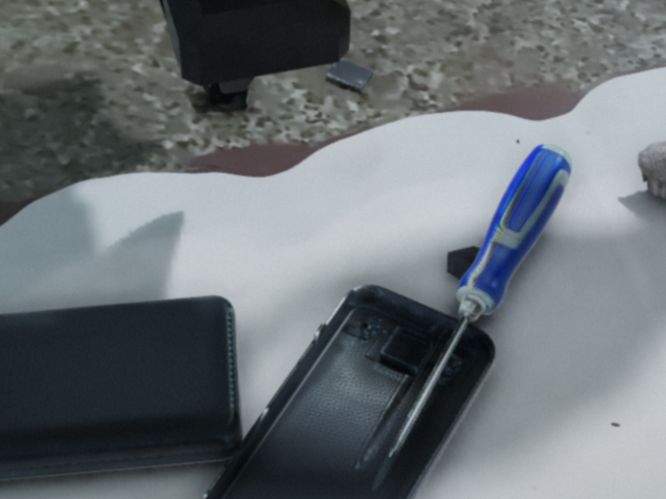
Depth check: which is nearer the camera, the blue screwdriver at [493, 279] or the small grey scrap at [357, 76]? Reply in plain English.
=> Pretty sure it's the blue screwdriver.
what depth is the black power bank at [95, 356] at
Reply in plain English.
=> About 561 mm from the camera.
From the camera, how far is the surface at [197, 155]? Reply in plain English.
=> Approximately 656 mm.
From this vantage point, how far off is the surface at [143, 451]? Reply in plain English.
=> Roughly 540 mm.
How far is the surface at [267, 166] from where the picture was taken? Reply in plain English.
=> Close to 651 mm.
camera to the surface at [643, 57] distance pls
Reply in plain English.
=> It's roughly 687 mm from the lens.
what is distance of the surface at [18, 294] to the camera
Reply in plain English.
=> 608 mm.
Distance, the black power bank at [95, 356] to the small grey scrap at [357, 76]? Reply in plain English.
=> roughly 203 mm
